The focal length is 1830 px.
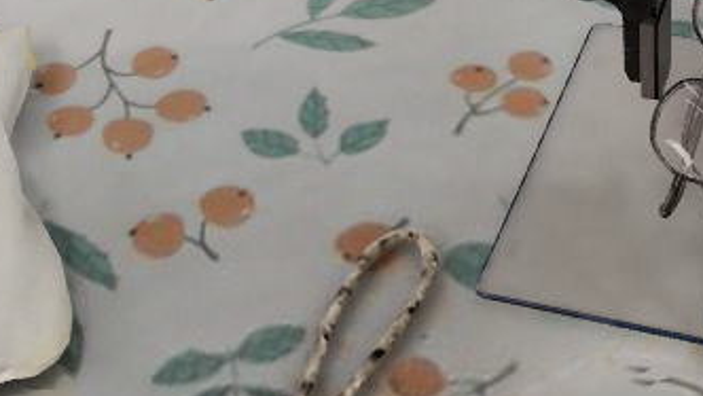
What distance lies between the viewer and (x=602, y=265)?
66.5 centimetres

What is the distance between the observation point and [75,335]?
673 mm

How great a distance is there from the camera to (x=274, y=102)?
2.467ft

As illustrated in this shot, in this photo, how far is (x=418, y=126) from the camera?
73.3 cm

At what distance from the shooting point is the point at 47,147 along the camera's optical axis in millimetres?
747

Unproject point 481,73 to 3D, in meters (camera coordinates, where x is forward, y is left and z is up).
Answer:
(0.751, -0.053, 0.051)

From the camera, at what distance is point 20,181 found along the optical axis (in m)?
0.709

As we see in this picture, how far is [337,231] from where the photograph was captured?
0.696 meters

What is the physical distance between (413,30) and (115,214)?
0.499ft

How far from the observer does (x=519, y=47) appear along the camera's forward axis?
0.760m

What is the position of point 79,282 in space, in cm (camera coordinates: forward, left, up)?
(69.2, 10.1, -3.2)

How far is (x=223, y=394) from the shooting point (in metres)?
0.645

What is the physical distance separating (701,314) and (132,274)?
0.695 feet

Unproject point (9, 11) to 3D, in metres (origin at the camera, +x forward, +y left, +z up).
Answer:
(0.812, 0.147, 0.080)
